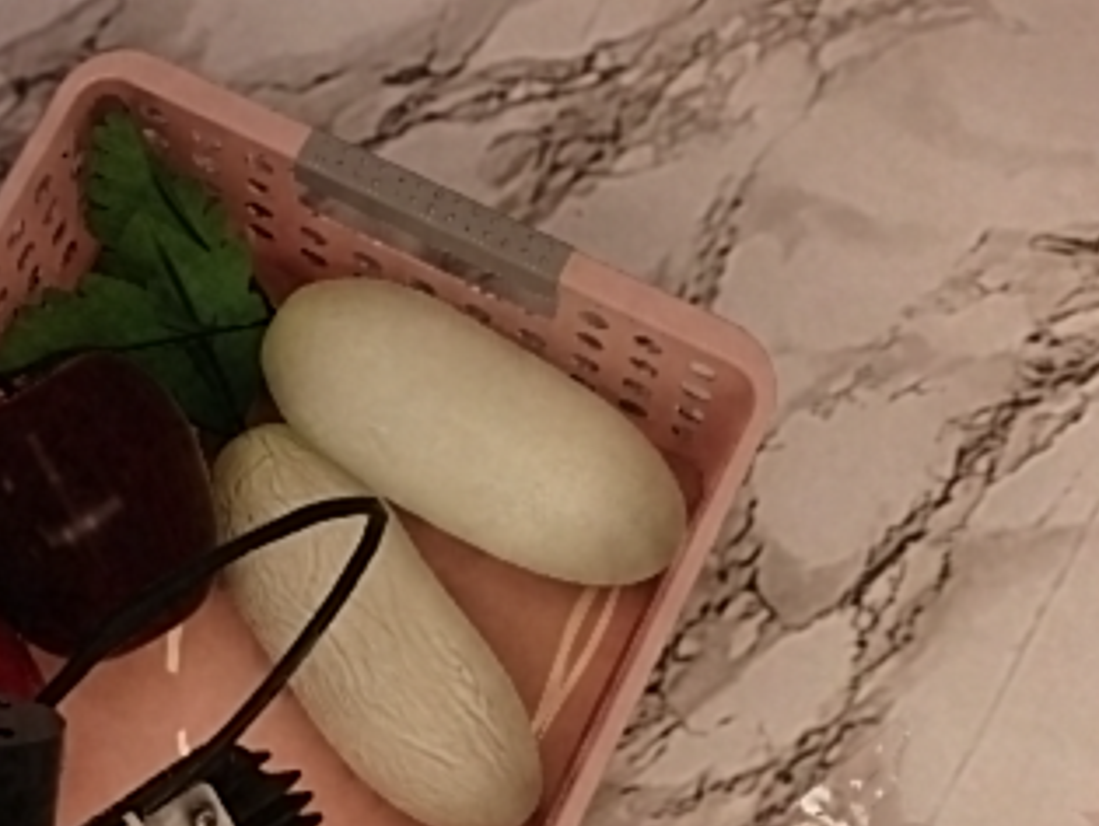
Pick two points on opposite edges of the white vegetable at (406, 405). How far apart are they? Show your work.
Actual size ≈ 17.9 cm
Opposite edges: (77, 285), (685, 507)
Size in pixels = √((685 - 77)² + (507 - 285)²) = 647 px
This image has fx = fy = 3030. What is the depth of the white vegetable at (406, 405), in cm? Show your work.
Distance = focal length · actual size / size in pixels = 3030 · 17.9 / 647 = 83.8 cm
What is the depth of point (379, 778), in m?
0.813
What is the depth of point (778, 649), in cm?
86.4
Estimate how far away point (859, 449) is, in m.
0.882
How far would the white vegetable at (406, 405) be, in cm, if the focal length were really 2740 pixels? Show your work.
Distance = focal length · actual size / size in pixels = 2740 · 17.9 / 647 = 75.8 cm
